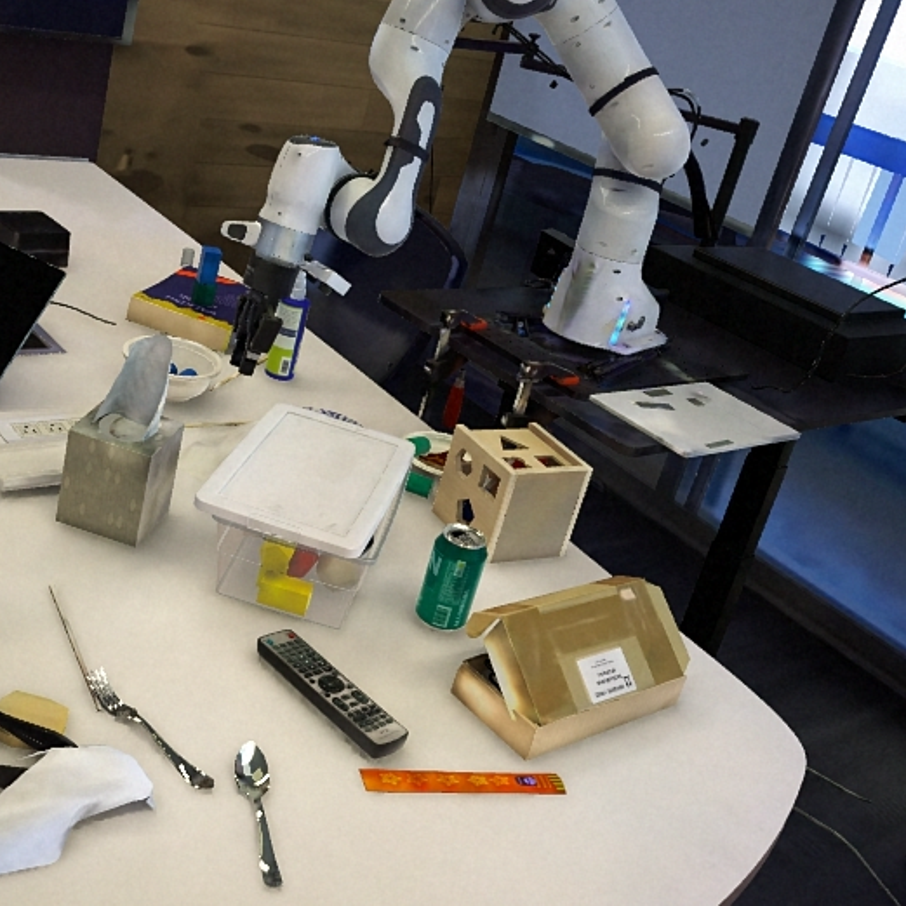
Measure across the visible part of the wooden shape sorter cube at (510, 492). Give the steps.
True span ≈ 19.6 cm
Edge pixels: (442, 473), (578, 512)
Span in the image = √((578 − 442)² + (512 − 473)²) = 141 px
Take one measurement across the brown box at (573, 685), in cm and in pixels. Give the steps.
True span ≈ 16.1 cm
Edge pixels: (540, 596), (592, 735)
Span in the image = √((592 − 540)² + (735 − 596)²) = 148 px
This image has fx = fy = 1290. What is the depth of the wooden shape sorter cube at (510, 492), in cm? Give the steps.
Distance from the camera = focal length × true span ÷ span in the image = 1290 × 19.6 ÷ 141 = 179.3 cm
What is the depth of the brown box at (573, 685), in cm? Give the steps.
Distance from the camera = focal length × true span ÷ span in the image = 1290 × 16.1 ÷ 148 = 140.3 cm
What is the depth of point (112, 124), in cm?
344.6
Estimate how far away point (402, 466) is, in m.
1.653
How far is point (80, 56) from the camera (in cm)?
297.7
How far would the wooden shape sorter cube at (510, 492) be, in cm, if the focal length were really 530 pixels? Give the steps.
Distance from the camera = focal length × true span ÷ span in the image = 530 × 19.6 ÷ 141 = 73.7 cm
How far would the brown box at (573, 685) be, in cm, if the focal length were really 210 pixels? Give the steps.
Distance from the camera = focal length × true span ÷ span in the image = 210 × 16.1 ÷ 148 = 22.8 cm
